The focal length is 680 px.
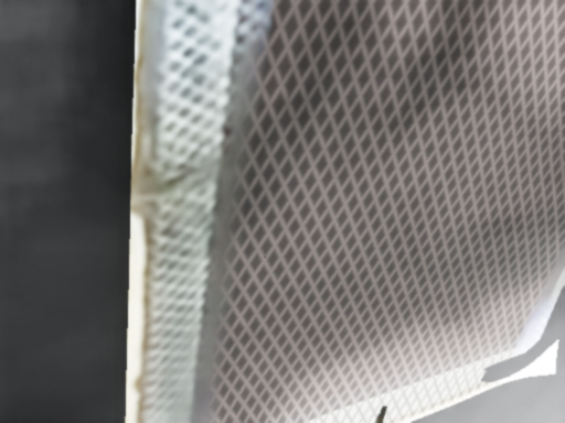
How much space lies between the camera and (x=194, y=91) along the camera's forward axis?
0.105m

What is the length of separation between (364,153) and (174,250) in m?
0.041

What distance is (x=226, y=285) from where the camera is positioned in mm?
132

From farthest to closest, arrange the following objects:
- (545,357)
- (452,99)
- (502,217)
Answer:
1. (545,357)
2. (502,217)
3. (452,99)

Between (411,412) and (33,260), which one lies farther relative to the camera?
(411,412)

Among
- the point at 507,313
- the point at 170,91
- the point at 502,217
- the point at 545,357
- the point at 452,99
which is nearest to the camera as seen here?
the point at 170,91

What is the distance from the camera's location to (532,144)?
0.156 meters

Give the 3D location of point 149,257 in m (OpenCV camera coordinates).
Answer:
(-0.023, 0.008, 0.116)

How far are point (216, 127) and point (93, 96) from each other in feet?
0.068

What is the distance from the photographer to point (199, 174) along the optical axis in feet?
0.372

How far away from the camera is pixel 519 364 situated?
21.4 cm

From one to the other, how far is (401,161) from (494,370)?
10.0cm

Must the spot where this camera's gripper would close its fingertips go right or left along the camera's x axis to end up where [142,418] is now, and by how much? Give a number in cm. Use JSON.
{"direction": "left", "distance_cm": 2.4}

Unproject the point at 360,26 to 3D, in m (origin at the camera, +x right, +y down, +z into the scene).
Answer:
(0.013, -0.031, 0.115)

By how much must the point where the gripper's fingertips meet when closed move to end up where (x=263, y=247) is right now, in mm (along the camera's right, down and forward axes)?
(1, -31, 27)

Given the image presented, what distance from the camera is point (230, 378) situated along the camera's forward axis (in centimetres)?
14.7

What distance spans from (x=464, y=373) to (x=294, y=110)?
116mm

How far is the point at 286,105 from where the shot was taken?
11.6 cm

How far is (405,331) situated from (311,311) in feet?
0.112

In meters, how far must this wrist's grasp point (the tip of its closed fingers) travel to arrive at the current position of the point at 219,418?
0.048

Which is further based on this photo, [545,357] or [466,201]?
[545,357]

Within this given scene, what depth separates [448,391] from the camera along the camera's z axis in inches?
7.84

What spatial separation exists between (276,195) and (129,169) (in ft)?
0.097

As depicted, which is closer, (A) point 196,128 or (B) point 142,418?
(A) point 196,128

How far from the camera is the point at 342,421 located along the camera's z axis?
0.179 metres

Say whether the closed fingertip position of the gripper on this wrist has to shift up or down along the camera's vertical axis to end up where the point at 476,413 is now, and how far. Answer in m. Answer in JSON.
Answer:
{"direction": "down", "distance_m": 0.027}

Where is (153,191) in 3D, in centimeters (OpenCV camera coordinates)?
(-2.1, -0.3, 11.0)
